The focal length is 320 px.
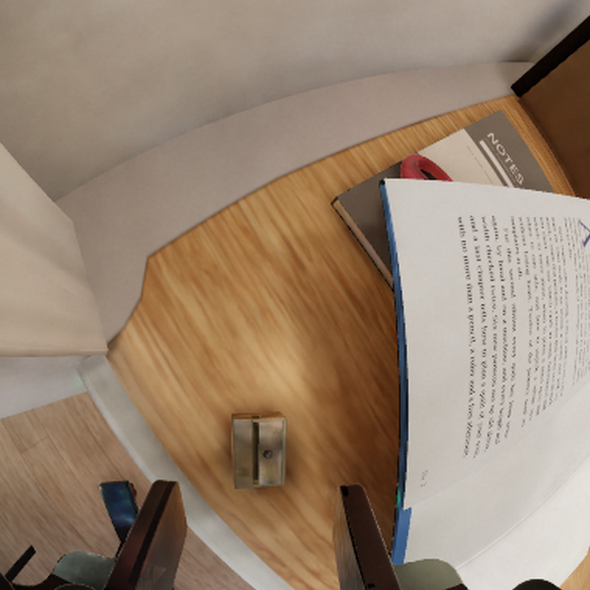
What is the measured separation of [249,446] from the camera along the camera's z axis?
0.11 metres

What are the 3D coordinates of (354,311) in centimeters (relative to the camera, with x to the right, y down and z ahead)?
(2.6, 0.7, 13.7)

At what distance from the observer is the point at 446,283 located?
0.08 meters

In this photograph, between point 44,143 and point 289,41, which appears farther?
point 289,41

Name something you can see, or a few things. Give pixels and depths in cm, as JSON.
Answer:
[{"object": "open book", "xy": [506, 409], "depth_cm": 8.8}, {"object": "pencil sharpener", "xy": [261, 458], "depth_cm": 10.8}]

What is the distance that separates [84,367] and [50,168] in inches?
3.27

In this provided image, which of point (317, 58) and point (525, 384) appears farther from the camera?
point (317, 58)

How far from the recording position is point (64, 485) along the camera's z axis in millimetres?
628

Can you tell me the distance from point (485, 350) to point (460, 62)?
0.27 metres

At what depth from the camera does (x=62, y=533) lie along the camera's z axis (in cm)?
58.7

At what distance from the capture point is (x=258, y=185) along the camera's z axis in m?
0.14

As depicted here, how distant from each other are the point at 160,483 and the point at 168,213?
0.10 m

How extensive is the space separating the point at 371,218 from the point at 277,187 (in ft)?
0.15

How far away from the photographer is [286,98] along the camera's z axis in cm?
14.9

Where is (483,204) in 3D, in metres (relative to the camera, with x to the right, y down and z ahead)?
(0.058, -0.027, 0.082)

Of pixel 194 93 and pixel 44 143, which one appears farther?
pixel 194 93

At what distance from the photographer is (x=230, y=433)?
0.12m

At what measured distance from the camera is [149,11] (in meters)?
0.06
